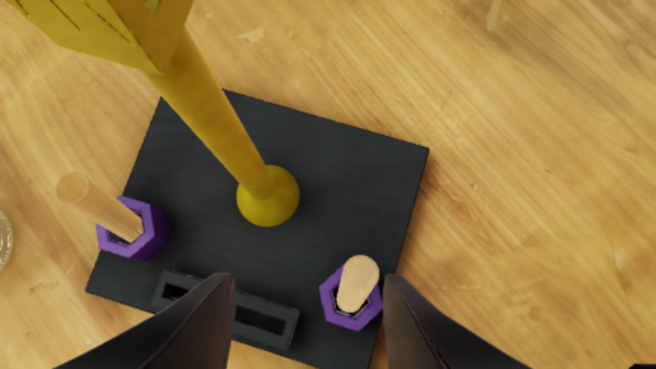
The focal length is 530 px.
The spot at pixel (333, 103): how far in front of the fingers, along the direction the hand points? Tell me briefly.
The spot at pixel (333, 103): 0.151 metres.
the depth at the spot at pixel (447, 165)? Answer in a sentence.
I'd say 0.281 metres.
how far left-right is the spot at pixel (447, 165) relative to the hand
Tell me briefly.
Maybe 0.068 metres to the right.
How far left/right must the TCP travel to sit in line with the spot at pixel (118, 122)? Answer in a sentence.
My estimate is 0.111 metres to the left.
